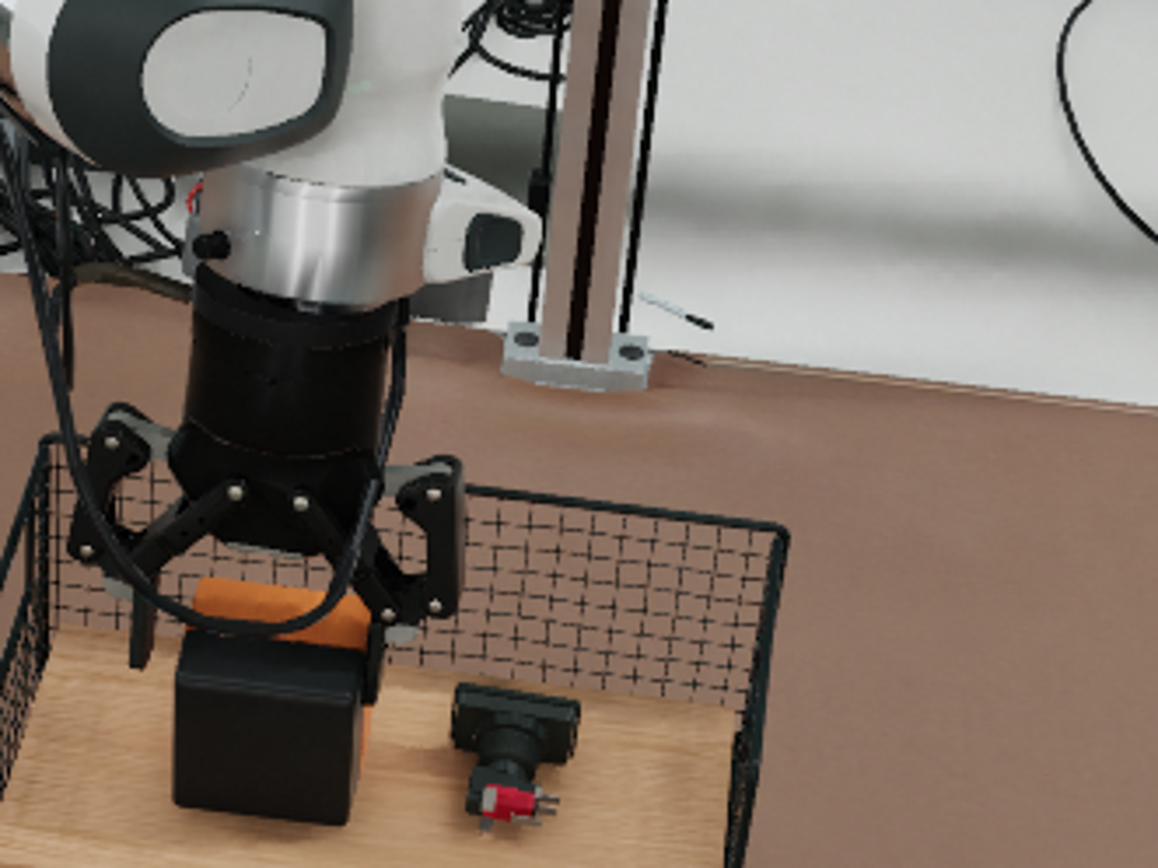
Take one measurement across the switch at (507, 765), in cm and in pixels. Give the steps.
Real size ~ 5.5 cm
Opposite edges: (500, 818), (519, 689)
Size in the image = sqrt((519 - 500)**2 + (818 - 689)**2) = 130 px
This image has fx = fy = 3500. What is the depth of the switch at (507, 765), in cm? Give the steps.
Distance = focal length * real size / size in the image = 3500 * 5.5 / 130 = 148.1 cm
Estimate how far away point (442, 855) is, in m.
1.403
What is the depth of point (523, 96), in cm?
221.0
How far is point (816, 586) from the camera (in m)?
1.839
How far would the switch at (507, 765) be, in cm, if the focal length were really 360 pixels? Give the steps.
Distance = focal length * real size / size in the image = 360 * 5.5 / 130 = 15.2 cm
